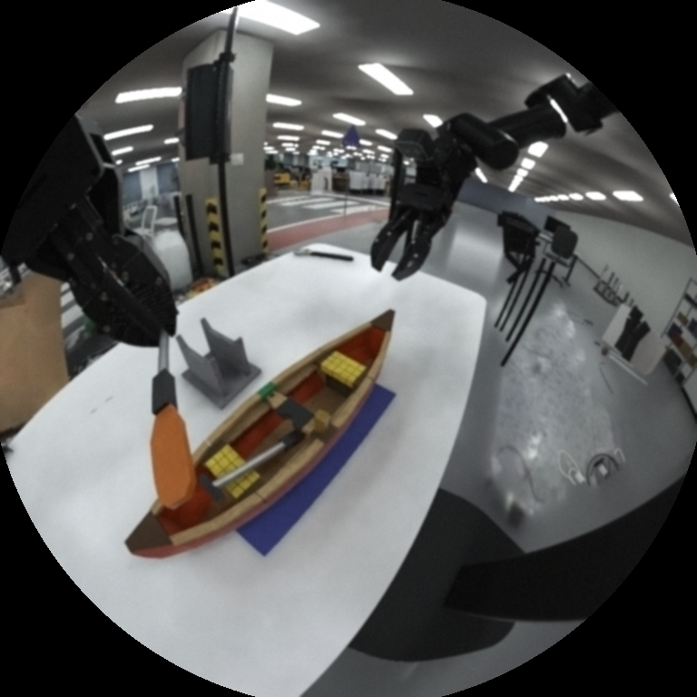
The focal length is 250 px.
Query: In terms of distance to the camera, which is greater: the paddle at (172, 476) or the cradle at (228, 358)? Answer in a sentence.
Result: Of the paddle at (172, 476) and the cradle at (228, 358), the one sitting further away is the cradle.
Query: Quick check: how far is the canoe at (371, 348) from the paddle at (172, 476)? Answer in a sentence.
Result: The straight-line distance between the canoe at (371, 348) and the paddle at (172, 476) is 32.5 centimeters.
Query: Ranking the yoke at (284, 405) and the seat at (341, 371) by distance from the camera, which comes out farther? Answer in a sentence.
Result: Measured from the camera, the farther of the yoke at (284, 405) and the seat at (341, 371) is the seat.
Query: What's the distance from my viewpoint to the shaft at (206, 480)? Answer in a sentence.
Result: Relative to the camera, the shaft at (206, 480) sits at a depth of 15.1 centimeters.
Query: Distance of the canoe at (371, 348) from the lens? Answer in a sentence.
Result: From where the picture was taken, the canoe at (371, 348) is about 37.7 centimeters away.
